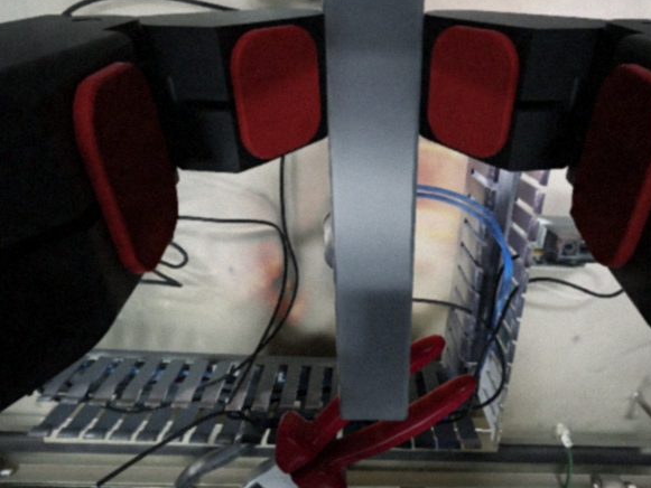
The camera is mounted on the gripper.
Measure the spot at pixel (601, 321) to the spot at pixel (532, 371), straight line. Answer in centimetres. 5.8 centimeters
Can you tell how far the red handled cutting pliers at (299, 439) is from the camera (centimetres)? 24.4 centimeters
20 centimeters — is the grey duct cover at (392, 45) closer than that to the camera? True or false? true
Pick the farther one: the spot at pixel (532, 371) or the spot at pixel (121, 268). the spot at pixel (532, 371)
The spot at pixel (601, 321) further away than the spot at pixel (410, 133)? True or false? true
Of the spot at pixel (0, 41) and the spot at pixel (270, 137), is the latter farther from the camera? True or false? true
How far is the grey duct cover at (392, 45) away from the red handled cutting pliers at (299, 439) (centimetres)? 20.7 centimeters
